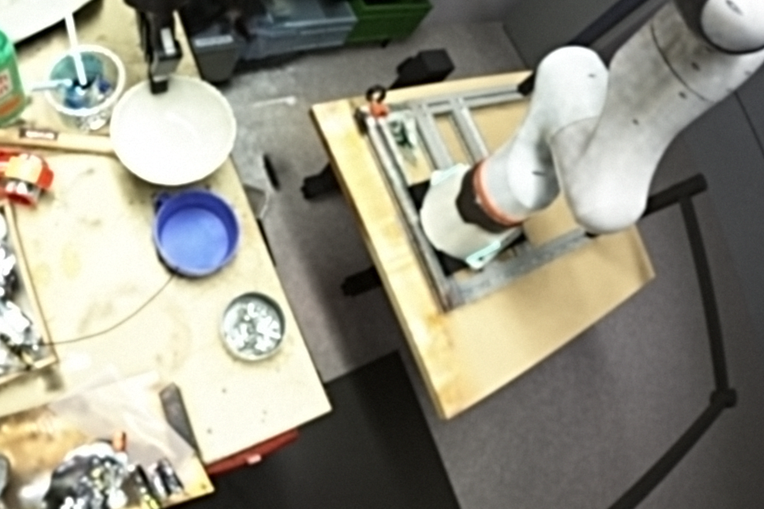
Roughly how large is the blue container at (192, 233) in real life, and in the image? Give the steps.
Actual span ≈ 10.6 cm
Opposite edges: (197, 189), (197, 275)
Span in the image = 275 - 189 = 86 px
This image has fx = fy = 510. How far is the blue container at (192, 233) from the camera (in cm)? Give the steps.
Distance from the camera = focal length × actual span / span in the image = 510 × 10.6 / 86 = 62.9 cm
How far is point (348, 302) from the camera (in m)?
1.719
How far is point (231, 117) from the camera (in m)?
0.575
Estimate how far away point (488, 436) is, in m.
1.766
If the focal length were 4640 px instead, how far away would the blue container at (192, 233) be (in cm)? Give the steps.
Distance from the camera = focal length × actual span / span in the image = 4640 × 10.6 / 86 = 571.9 cm
